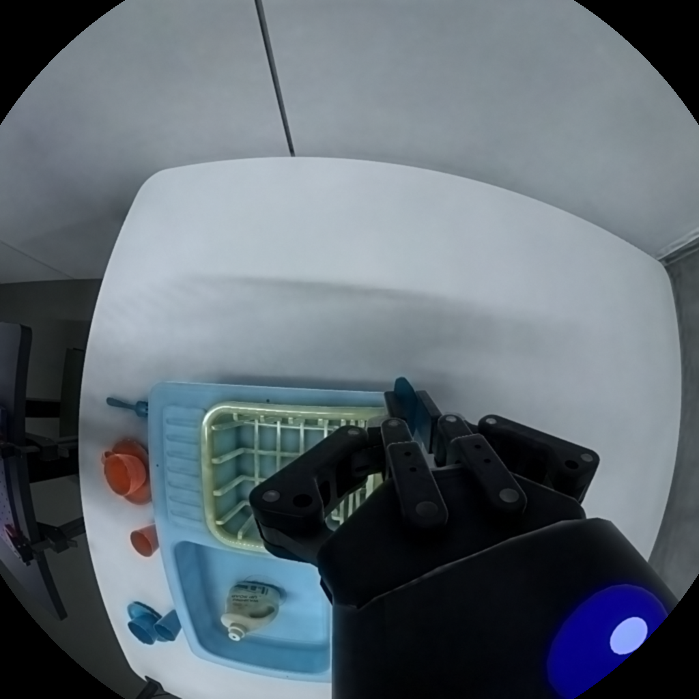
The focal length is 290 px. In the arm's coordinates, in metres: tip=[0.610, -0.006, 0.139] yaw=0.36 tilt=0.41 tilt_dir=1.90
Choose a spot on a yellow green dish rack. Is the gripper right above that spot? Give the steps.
Yellow green dish rack: at (209, 496)
Where the gripper would land: (388, 402)
Gap right in the image ~ -0.163 m
Gap up in the image ~ -0.084 m
Image right, in the arm's axes = (cos(yaw), sin(yaw)) = (cos(0.36), sin(0.36)) = (0.936, 0.352)
Image up, in the arm's axes = (-sin(yaw), cos(yaw)) = (-0.352, 0.936)
Move = gap right * image right + gap up * image up = -0.163 * (0.936, 0.352) + (-0.084) * (-0.352, 0.936) = (-0.123, -0.136) m
New position = tip + move = (0.610, -0.006) + (-0.123, -0.136) = (0.487, -0.142) m
Distance to move = sqrt((-0.123)**2 + (-0.136)**2) = 0.183 m
Lined up (within 0.02 m)? 0.183 >= 0.02, so no
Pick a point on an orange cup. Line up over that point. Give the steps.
Orange cup: at (119, 469)
Where the gripper would land: (388, 402)
Gap right in the image ~ -0.373 m
Gap up in the image ~ -0.104 m
Image right, in the arm's axes = (cos(yaw), sin(yaw)) = (cos(0.36), sin(0.36)) = (0.936, 0.352)
Image up, in the arm's axes = (-sin(yaw), cos(yaw)) = (-0.352, 0.936)
Move = gap right * image right + gap up * image up = -0.373 * (0.936, 0.352) + (-0.104) * (-0.352, 0.936) = (-0.313, -0.229) m
New position = tip + move = (0.610, -0.006) + (-0.313, -0.229) = (0.297, -0.235) m
Distance to move = sqrt((-0.313)**2 + (-0.229)**2) = 0.388 m
Lined up to begin with (within 0.02 m)? 0.388 >= 0.02, so no
